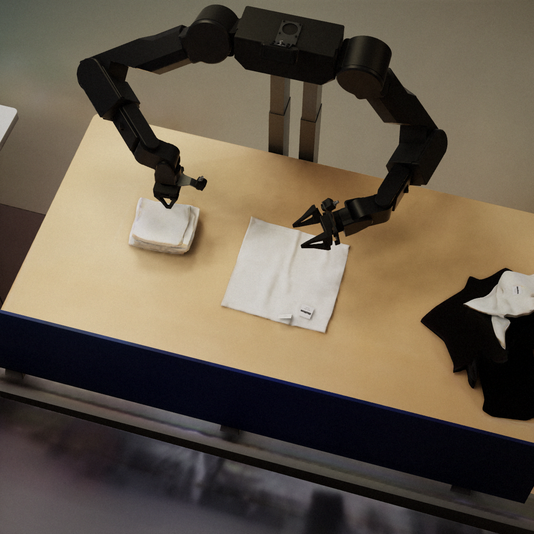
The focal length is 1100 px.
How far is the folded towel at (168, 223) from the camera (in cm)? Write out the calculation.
Real span ≈ 14.4 cm
Edge pixels: (136, 218), (187, 227)
Span in pixels = √((187 − 136)² + (227 − 218)²) = 52 px
Distance = focal length × real span / span in pixels = 1100 × 14.4 / 52 = 304.6 cm
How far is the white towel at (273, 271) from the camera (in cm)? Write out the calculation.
Real span ≈ 29.9 cm
Edge pixels: (236, 261), (338, 291)
Span in pixels = √((338 − 236)² + (291 − 261)²) = 106 px
Distance = focal length × real span / span in pixels = 1100 × 29.9 / 106 = 310.3 cm
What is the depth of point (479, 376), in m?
2.905
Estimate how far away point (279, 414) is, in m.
2.594
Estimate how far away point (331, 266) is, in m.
3.083
